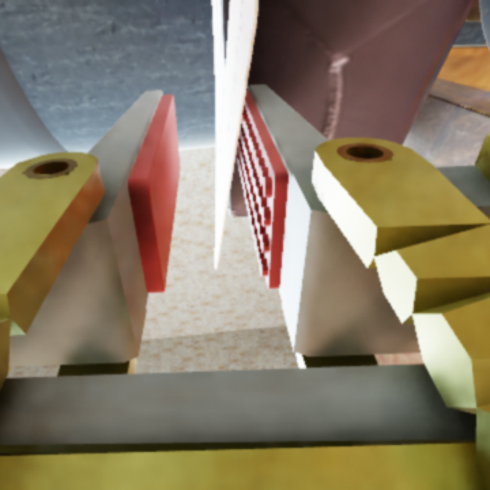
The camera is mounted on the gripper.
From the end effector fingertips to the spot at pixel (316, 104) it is 0.038 m.
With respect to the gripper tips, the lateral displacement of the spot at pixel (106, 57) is 0.101 m left.
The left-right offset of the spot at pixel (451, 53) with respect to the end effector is 0.220 m right.
